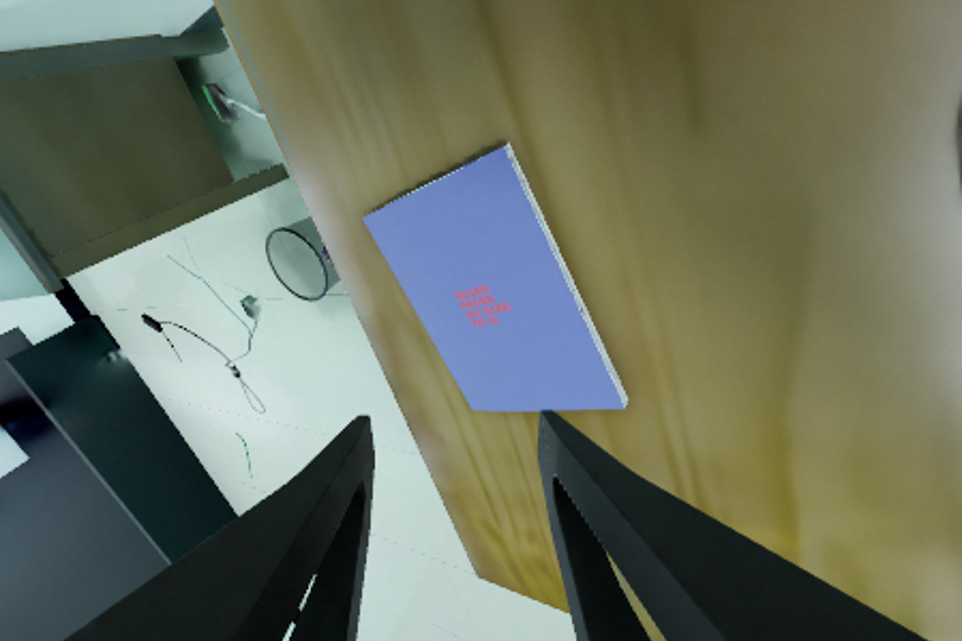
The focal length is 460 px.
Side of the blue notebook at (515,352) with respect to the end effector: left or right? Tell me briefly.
Right, judging by the image.
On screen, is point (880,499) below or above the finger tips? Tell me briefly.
In the image, point (880,499) is below the finger tips.
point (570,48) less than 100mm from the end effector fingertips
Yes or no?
No.
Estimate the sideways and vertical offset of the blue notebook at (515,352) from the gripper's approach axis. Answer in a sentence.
It's 63mm right and 122mm down in the gripper's frame.
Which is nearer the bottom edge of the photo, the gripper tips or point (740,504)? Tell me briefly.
Point (740,504) is nearer the bottom of the photo than the gripper tips.
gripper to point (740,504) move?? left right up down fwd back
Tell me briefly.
226mm right, 209mm down and 163mm forward.
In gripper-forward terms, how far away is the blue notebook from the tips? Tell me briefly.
The blue notebook: 231mm.
